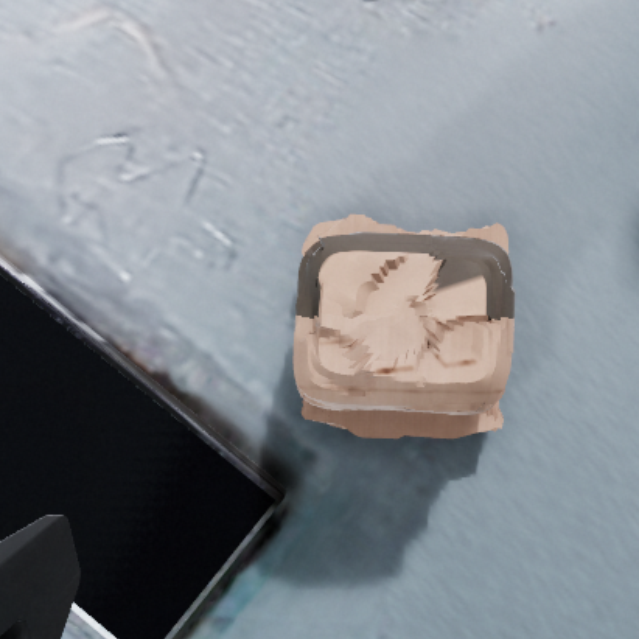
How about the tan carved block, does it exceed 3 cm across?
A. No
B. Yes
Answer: B.
